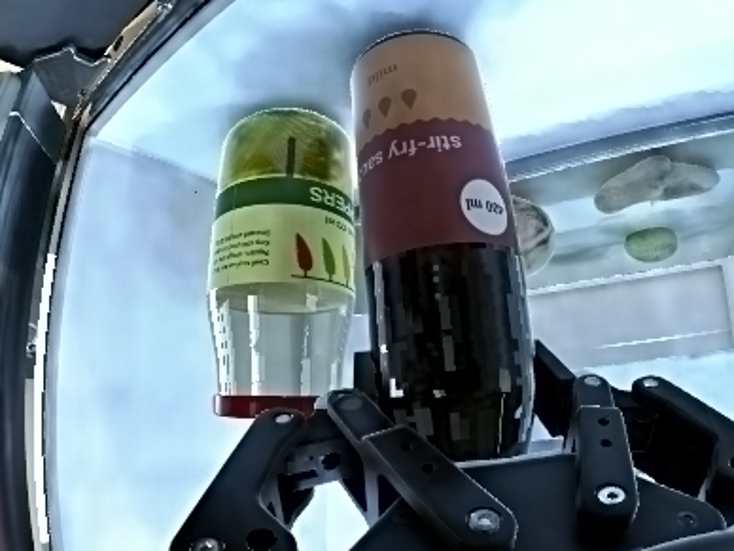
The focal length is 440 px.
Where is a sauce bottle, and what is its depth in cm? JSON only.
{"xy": [456, 302], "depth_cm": 13.1}
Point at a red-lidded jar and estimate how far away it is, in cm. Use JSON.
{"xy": [279, 281], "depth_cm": 18.7}
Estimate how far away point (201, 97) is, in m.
0.20
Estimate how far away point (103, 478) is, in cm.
19.8
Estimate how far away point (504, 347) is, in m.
0.13
